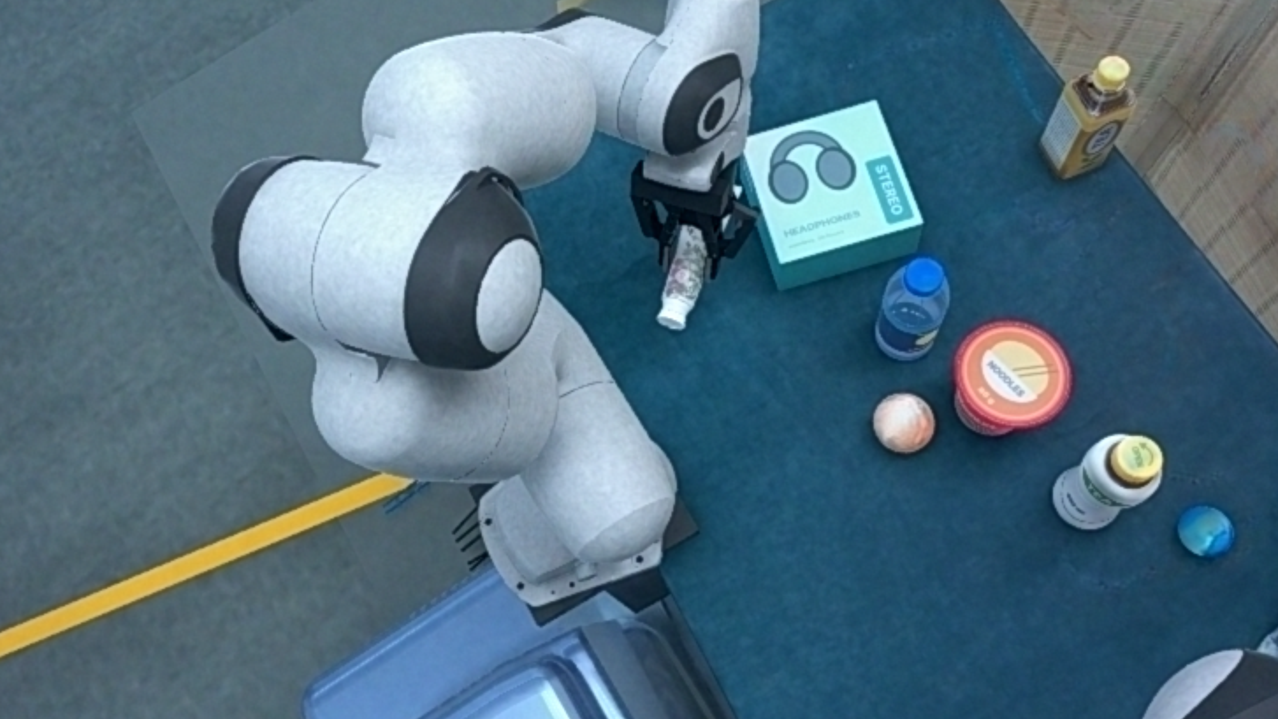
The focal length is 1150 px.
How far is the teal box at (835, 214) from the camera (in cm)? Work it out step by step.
Actual span ≈ 18.2 cm
Opposite edges: (808, 119), (851, 270)
Apparent span = √((851 − 808)² + (270 − 119)²) = 157 px
Depth = focal length × actual span / apparent span = 1150 × 18.2 / 157 = 133.3 cm
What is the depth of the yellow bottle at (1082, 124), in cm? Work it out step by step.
Actual span ≈ 7.4 cm
Opposite edges: (1053, 110), (1114, 141)
Apparent span = √((1114 − 1053)² + (141 − 110)²) = 68 px
Depth = focal length × actual span / apparent span = 1150 × 7.4 / 68 = 125.1 cm
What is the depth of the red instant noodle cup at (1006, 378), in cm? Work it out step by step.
Actual span ≈ 11.0 cm
Opposite edges: (954, 378), (1070, 378)
Apparent span = 1070 − 954 = 116 px
Depth = focal length × actual span / apparent span = 1150 × 11.0 / 116 = 109.1 cm
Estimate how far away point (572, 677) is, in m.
1.252
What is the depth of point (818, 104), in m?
1.443
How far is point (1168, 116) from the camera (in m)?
1.887
